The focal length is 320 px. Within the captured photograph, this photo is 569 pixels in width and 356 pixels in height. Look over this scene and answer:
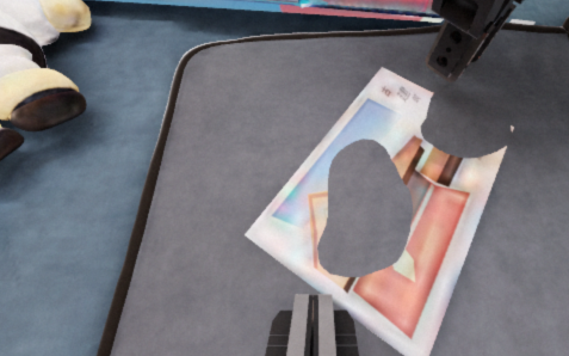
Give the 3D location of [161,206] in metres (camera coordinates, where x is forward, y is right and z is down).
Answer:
(0.179, -0.062, 0.014)

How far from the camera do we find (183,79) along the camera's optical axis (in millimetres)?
215

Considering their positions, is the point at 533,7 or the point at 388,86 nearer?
the point at 388,86

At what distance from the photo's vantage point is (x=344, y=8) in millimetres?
221

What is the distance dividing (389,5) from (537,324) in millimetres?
206

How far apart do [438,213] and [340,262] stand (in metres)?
0.057

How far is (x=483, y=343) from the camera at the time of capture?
134 mm

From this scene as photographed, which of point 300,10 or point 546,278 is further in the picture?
point 300,10

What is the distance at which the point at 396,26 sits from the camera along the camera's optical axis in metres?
0.235

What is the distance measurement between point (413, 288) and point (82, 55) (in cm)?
26.4

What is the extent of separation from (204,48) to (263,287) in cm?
16.5

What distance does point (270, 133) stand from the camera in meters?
0.194

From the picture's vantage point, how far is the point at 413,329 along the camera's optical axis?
138 mm

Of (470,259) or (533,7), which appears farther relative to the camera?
(533,7)

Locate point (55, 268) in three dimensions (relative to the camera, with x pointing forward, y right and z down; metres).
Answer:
(0.176, -0.110, 0.043)

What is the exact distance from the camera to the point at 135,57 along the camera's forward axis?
241 millimetres

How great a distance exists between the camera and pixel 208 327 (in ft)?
0.491
